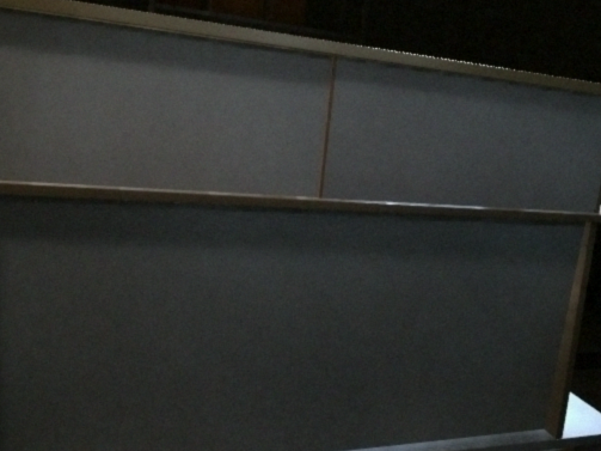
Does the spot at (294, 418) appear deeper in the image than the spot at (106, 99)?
yes
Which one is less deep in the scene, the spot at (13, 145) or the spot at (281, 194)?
spot at (13, 145)
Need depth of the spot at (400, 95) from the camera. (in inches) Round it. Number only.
19
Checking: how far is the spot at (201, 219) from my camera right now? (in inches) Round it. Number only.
19
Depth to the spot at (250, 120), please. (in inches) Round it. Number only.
18
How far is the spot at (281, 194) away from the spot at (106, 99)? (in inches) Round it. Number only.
6
